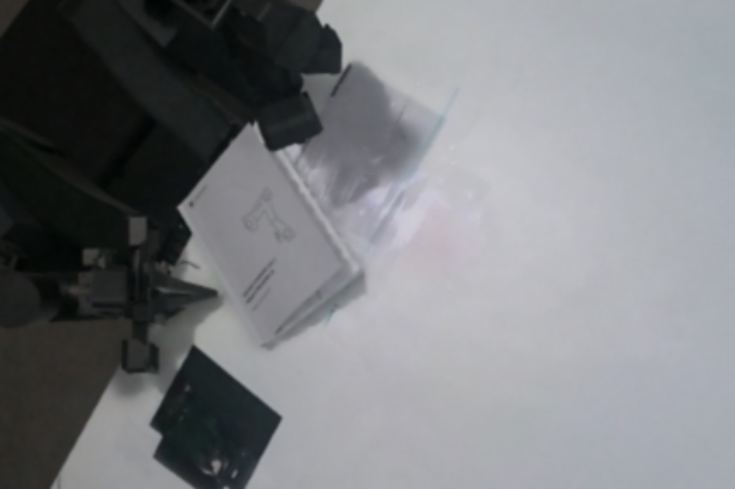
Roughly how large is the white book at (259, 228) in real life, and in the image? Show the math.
Physical size ≈ 22.1 cm
Edge pixels: (215, 161), (313, 310)
Size in the image = √((313 − 215)² + (310 − 161)²) = 178 px
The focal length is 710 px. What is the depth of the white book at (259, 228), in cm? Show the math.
Distance = focal length × physical size / size in the image = 710 × 22.1 / 178 = 88.2 cm
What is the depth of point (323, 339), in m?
0.828
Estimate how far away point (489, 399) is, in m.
0.771
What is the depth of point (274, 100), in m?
0.781
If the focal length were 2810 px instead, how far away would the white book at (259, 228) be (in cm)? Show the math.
Distance = focal length × physical size / size in the image = 2810 × 22.1 / 178 = 348.9 cm
